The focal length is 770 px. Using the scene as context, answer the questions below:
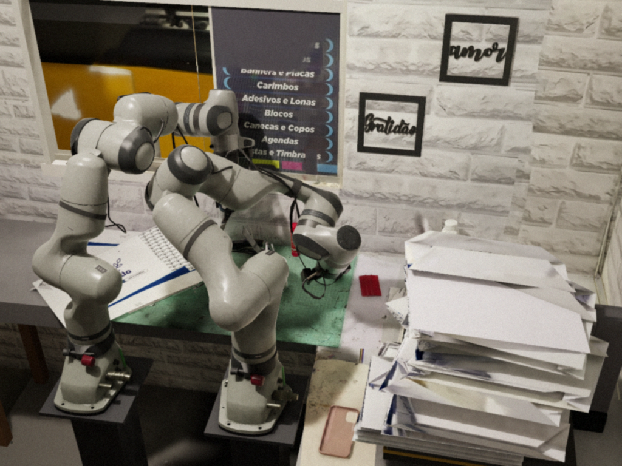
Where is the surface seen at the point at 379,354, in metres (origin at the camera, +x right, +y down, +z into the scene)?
(0.169, 0.302, 1.900)

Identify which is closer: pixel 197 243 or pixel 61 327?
pixel 197 243

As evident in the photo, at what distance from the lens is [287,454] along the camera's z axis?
84.72 inches

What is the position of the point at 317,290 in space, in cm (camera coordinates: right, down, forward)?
(2.0, 18.0, 240.0)

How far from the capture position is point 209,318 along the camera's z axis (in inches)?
90.31

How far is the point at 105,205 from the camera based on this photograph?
184.0cm

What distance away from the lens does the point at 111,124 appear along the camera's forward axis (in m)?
1.856

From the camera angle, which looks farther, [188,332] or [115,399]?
[188,332]

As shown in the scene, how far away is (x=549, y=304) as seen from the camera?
5.394 feet

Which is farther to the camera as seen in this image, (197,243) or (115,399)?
(115,399)

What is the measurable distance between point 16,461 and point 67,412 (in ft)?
3.248

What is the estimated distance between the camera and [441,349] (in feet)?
5.385

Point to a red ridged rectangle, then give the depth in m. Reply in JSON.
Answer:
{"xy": [366, 286], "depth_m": 2.411}

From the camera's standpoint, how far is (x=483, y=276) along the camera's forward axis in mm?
1656

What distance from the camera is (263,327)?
1.873 m

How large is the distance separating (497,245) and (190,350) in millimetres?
1563

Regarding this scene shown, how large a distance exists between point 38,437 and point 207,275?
1491 mm

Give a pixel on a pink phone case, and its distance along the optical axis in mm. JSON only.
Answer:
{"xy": [344, 415], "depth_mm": 1976}

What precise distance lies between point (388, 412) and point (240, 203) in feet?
2.095
